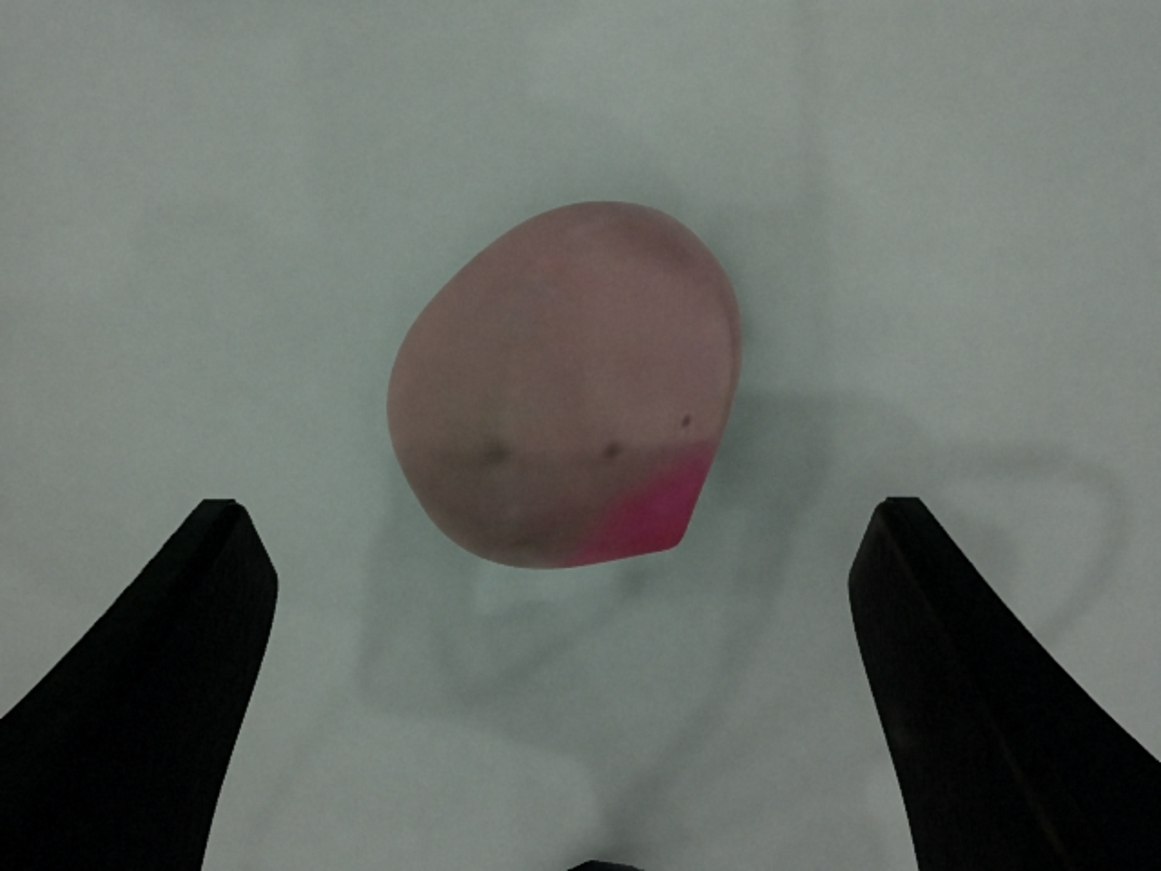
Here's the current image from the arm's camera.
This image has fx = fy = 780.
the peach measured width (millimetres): 51
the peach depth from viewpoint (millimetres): 109
